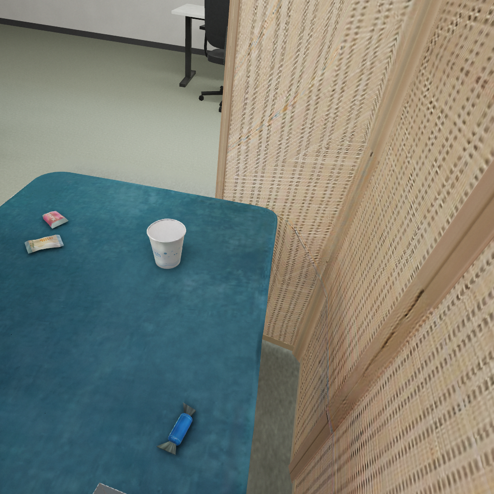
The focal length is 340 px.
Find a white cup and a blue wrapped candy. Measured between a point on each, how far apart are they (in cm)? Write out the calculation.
White cup: at (165, 232), depth ≈ 78.8 cm
Blue wrapped candy: at (188, 412), depth ≈ 53.6 cm
Offset across the image ≈ 30.9 cm
Depth offset = 78.8 - 53.6 = 25.2 cm
Total distance = √(offset across the image² + depth offset²) = √(30.9² + 25.2²) = 39.9 cm
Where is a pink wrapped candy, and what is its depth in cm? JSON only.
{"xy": [58, 219], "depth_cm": 84.2}
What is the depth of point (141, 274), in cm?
75.6
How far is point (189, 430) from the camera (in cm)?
52.5
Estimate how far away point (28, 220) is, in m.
0.847
